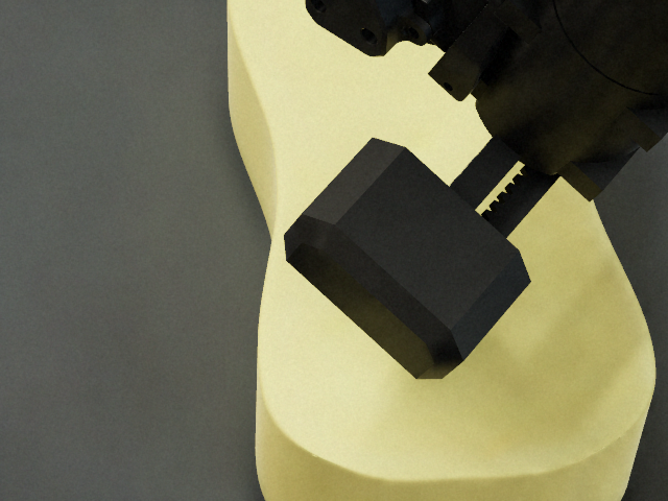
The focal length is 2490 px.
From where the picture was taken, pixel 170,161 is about 34.4 inches away.
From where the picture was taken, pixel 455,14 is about 27.6 inches away.
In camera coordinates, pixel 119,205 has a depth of 34.0 inches.
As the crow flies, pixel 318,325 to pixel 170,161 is 5.2 inches.
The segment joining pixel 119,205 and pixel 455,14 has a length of 8.0 inches.
